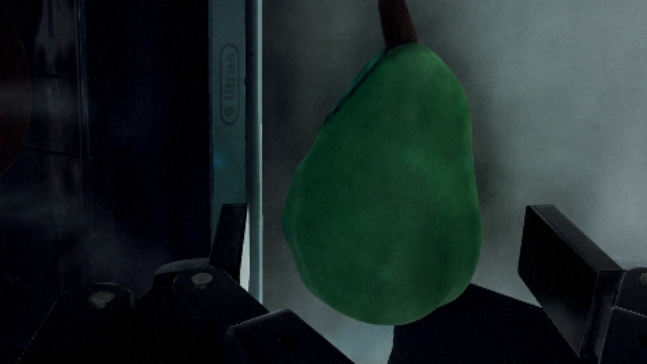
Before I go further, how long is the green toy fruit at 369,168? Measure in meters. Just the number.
0.074
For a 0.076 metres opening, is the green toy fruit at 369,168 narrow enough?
Yes
